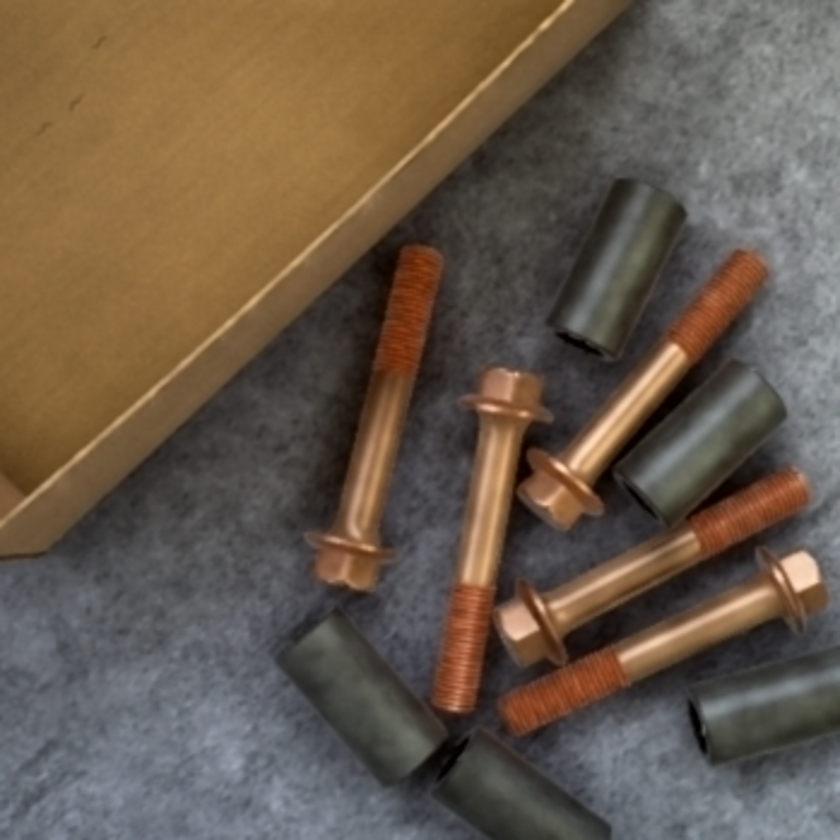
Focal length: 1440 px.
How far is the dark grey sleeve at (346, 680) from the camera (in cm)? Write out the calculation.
Physical span ≈ 3.7 cm
Edge pixels: (303, 630), (421, 766)
Span in pixels = sqrt((421 - 303)^2 + (766 - 630)^2) = 180 px
Distance from the camera = focal length * physical span / span in pixels = 1440 * 3.7 / 180 = 29.6 cm
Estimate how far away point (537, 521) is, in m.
0.317
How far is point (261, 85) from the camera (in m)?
0.312
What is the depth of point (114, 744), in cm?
30.8
